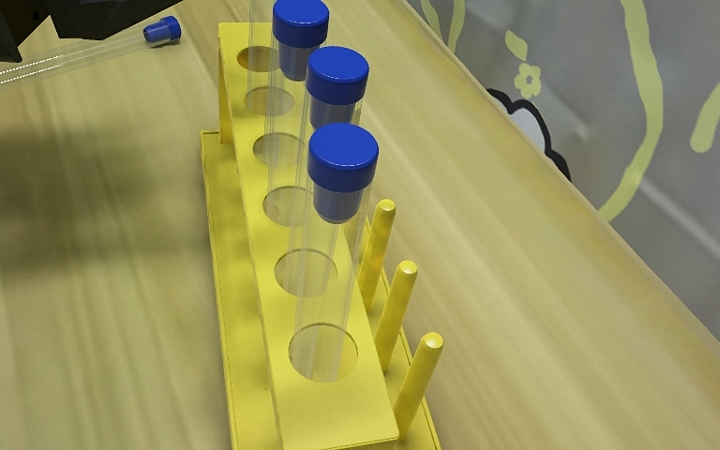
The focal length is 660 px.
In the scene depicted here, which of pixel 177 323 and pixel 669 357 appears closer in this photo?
pixel 177 323

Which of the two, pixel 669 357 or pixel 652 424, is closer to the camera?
pixel 652 424

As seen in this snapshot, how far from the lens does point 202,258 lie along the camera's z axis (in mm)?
333

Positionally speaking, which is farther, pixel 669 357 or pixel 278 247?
pixel 669 357

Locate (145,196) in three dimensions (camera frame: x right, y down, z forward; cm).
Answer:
(-11.6, -1.5, 35.6)

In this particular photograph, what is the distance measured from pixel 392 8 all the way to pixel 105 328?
0.349 m

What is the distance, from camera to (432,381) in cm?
30.5

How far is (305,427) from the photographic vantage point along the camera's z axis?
0.191m

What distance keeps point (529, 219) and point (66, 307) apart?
0.252 meters

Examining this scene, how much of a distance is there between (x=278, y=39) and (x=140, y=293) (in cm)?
17.3

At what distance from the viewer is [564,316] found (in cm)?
34.2

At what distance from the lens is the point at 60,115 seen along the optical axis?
1.276 feet

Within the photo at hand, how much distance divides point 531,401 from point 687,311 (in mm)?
116

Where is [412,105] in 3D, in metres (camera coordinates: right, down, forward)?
(0.036, -0.081, 0.446)

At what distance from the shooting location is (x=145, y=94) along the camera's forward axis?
1.357 feet

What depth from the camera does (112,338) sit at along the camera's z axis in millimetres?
296

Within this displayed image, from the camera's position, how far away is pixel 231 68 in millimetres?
302
